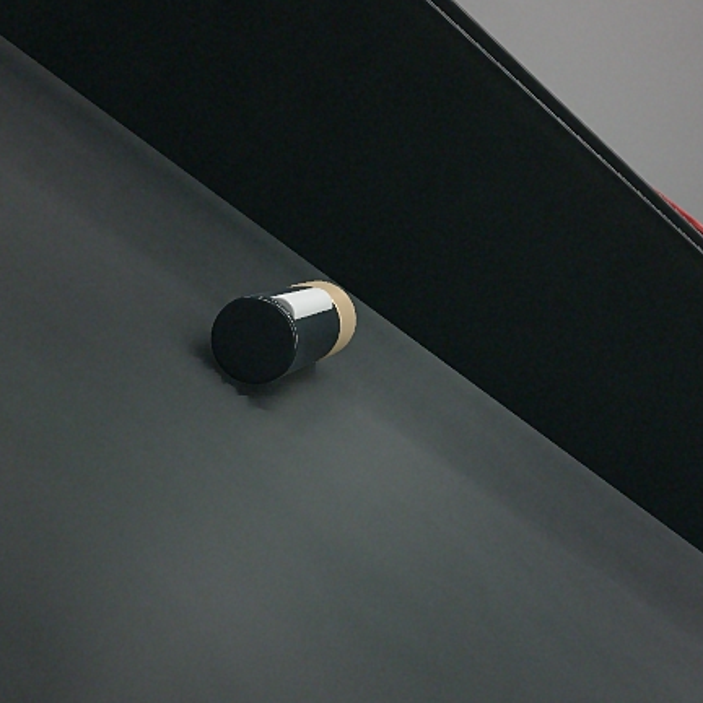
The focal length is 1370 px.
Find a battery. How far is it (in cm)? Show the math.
Position in the image: (244, 342)
Edge pixels: (266, 291), (299, 367)
Size in pixels = sqrt((299 - 266)**2 + (367 - 291)**2) = 83 px
Physical size ~ 1.3 cm
Distance from the camera = focal length * physical size / size in pixels = 1370 * 1.3 / 83 = 21.5 cm
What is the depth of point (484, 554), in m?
0.24
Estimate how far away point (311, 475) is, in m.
0.20
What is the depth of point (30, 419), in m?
0.15
